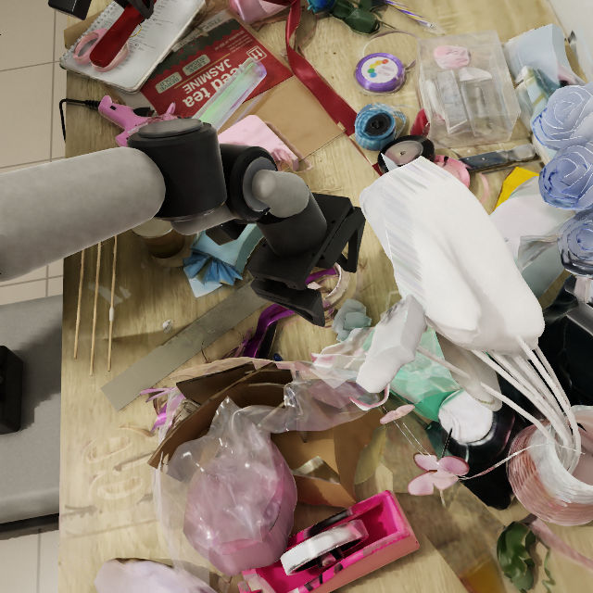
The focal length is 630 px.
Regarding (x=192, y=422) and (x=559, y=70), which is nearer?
(x=192, y=422)

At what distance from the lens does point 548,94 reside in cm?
78.6

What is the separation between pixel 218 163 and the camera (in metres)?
0.451

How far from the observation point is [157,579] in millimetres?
573

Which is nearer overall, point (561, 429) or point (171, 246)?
point (561, 429)

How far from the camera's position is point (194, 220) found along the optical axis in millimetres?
466

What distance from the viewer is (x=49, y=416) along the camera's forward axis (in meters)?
1.273

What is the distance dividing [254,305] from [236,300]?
0.072ft

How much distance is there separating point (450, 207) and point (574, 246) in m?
0.122

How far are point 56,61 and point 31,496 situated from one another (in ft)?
4.646

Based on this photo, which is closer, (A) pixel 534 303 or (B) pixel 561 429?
(A) pixel 534 303

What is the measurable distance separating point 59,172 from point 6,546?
1.239 metres

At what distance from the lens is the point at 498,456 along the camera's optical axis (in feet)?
1.979

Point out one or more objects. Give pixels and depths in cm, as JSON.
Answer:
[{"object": "grey ruler", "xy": [126, 381], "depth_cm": 70.6}, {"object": "red utility knife", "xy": [122, 26], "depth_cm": 83.0}]

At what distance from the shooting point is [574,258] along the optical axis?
1.610 ft

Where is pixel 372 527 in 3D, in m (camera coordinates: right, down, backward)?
(0.070, 0.213, -0.584)

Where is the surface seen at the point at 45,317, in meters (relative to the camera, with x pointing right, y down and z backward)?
(-0.545, 0.045, -1.378)

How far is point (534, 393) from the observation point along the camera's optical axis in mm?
485
